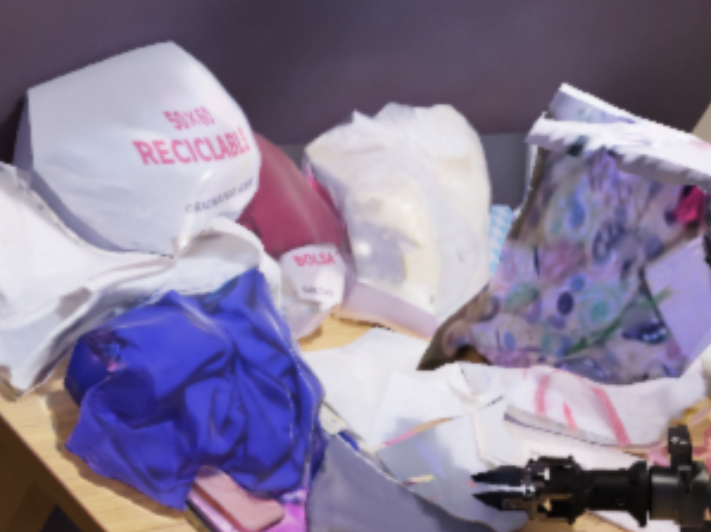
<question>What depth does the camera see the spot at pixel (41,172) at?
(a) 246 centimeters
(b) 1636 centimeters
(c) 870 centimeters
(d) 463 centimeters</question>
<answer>a</answer>
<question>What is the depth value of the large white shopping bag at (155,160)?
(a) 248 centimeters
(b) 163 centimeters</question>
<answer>a</answer>
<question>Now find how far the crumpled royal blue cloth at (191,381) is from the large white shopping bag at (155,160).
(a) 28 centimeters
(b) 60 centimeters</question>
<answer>a</answer>
